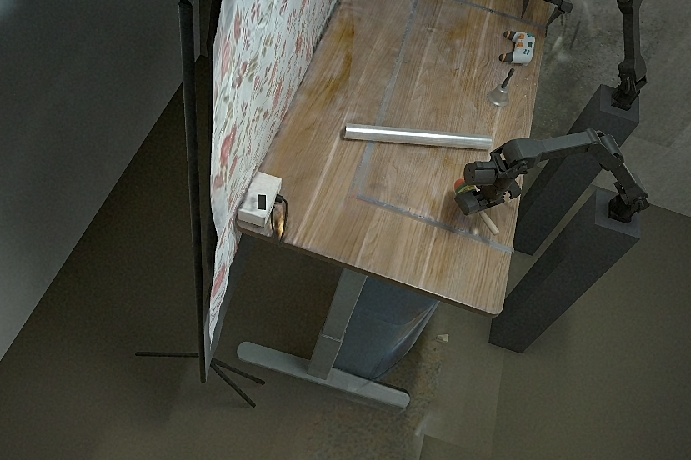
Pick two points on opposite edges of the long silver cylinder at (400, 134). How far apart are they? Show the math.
True span ≈ 45.1 cm
Edges: (344, 130), (491, 142)
Span in pixels = √((491 − 344)² + (142 − 130)²) = 147 px
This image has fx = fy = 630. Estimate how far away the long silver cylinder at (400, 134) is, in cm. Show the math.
Distance from the camera = focal length × true span ÷ span in pixels = 630 × 45.1 ÷ 147 = 193.3 cm
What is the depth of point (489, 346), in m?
2.54
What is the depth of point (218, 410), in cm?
222.2
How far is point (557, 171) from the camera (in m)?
2.38
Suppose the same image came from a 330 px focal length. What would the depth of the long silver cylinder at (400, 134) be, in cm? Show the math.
Distance from the camera = focal length × true span ÷ span in pixels = 330 × 45.1 ÷ 147 = 101.2 cm
